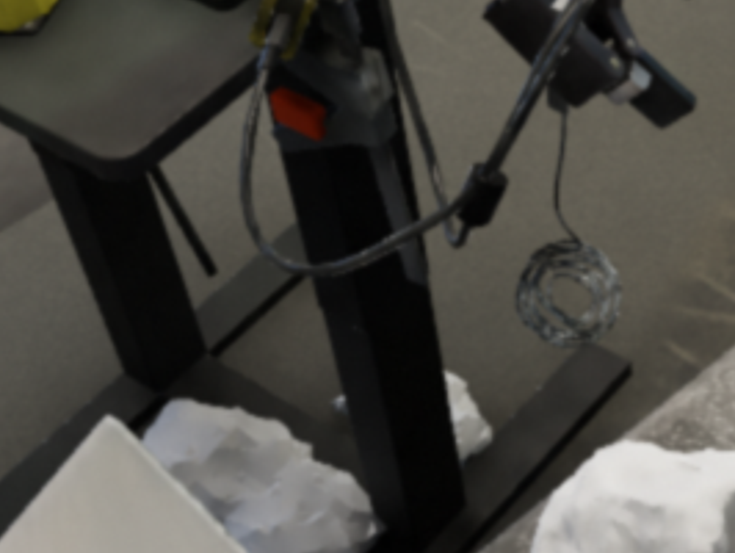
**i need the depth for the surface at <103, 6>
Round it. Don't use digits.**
One hundred eight centimetres.

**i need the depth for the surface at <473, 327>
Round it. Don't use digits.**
One hundred ninety-five centimetres.

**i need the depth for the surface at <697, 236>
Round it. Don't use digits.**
Two hundred centimetres.

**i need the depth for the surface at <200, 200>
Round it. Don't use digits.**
Two hundred seventeen centimetres.

